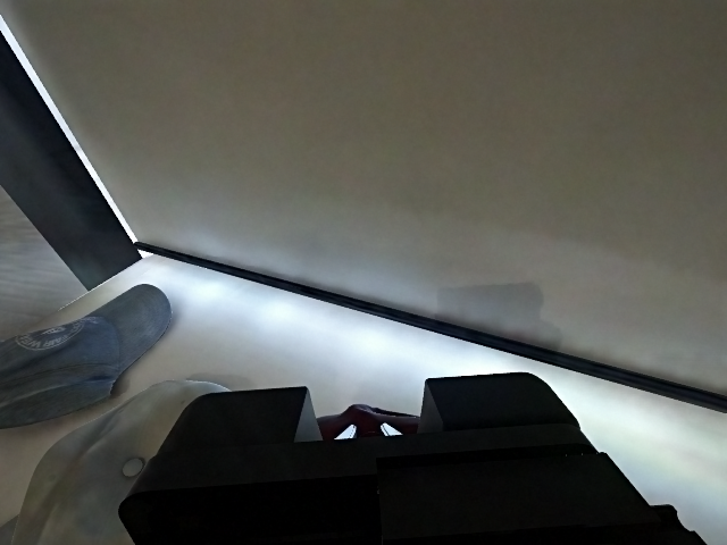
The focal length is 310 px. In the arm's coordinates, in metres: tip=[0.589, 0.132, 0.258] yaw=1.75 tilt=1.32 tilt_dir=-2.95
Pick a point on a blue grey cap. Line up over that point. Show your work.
Blue grey cap: pixel (63, 366)
Where the gripper would land: (382, 532)
Gap right in the picture ≈ -0.365 m
Gap up in the picture ≈ 0.172 m
Picture right, in the arm's axes = (cos(yaw), sin(yaw)) = (cos(1.75), sin(1.75)) = (-0.178, 0.984)
Picture up, in the arm's axes = (-sin(yaw), cos(yaw)) = (-0.984, -0.178)
Move = gap right * picture right + gap up * picture up = -0.365 * (-0.178, 0.984) + 0.172 * (-0.984, -0.178) = (-0.104, -0.390) m
Target = tip + move = (0.589, 0.132) + (-0.104, -0.390) = (0.485, -0.258) m
Length of the move = sqrt((-0.104)^2 + (-0.390)^2) = 0.404 m
Lined up already (within 0.02 m)? 0.404 >= 0.02, so no
